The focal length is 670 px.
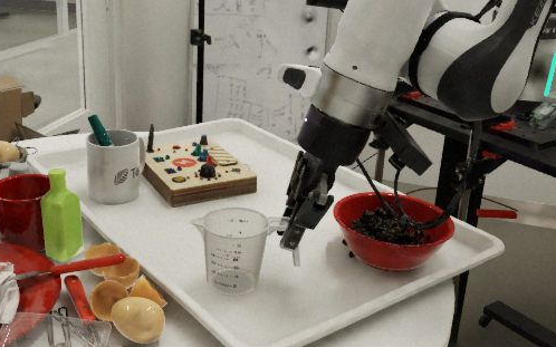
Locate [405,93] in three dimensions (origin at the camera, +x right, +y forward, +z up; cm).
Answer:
(23.5, 124.4, 14.8)

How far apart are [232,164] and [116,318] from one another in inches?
17.57

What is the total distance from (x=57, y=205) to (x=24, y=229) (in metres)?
0.068

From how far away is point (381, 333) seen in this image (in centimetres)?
78.4

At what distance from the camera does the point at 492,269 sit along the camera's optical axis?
2.406 metres

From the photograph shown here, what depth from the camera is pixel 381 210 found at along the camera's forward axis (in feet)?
3.211

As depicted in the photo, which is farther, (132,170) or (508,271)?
(508,271)

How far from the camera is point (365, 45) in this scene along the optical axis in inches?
27.87

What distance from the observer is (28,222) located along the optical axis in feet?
2.876

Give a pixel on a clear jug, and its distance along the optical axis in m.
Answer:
[240,227], 0.862 m

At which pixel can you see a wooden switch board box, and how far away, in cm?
(181, 185), 104.2 cm

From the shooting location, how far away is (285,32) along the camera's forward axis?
2.690 m

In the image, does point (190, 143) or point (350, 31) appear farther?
point (190, 143)

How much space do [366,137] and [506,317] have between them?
144.2cm

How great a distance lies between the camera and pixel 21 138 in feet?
5.417

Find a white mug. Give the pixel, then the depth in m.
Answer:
(103, 162), 1.005 m

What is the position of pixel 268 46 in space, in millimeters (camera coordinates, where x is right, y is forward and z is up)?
(-39, 2729, 519)

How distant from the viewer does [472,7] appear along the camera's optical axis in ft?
8.189

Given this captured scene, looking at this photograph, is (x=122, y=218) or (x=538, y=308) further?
(x=538, y=308)

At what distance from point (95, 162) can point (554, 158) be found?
27.01 inches
